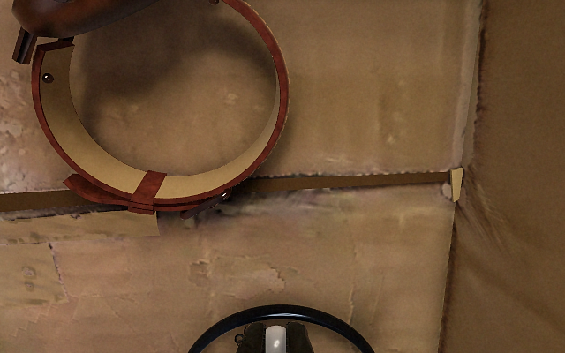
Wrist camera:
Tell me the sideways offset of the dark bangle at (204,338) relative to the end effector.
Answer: Left 0.9 inches
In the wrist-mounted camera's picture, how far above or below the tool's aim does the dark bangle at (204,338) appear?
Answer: Down 0.3 inches
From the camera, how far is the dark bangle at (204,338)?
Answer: Around 4.0 inches
